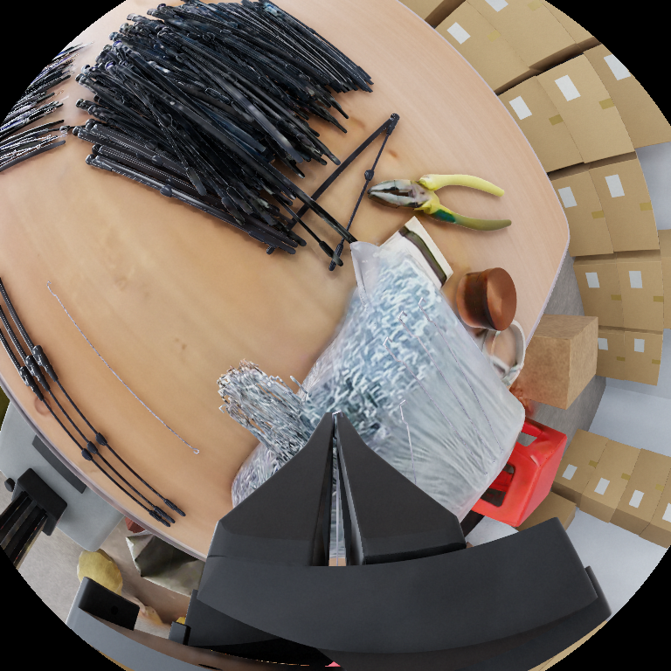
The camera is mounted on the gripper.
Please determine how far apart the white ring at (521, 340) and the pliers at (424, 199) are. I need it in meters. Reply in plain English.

Taking depth into account, the white ring at (521, 340) and the pliers at (424, 199) are 0.206 m apart.

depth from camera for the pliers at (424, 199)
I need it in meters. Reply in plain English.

The photo places the pliers at (424, 199) at a depth of 0.210 m.

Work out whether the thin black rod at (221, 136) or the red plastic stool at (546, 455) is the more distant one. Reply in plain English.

Between the thin black rod at (221, 136) and the red plastic stool at (546, 455), the one lying at greater depth is the red plastic stool.

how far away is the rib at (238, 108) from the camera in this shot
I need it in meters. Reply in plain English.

The estimated depth of the rib at (238, 108) from the camera is 0.126 m.

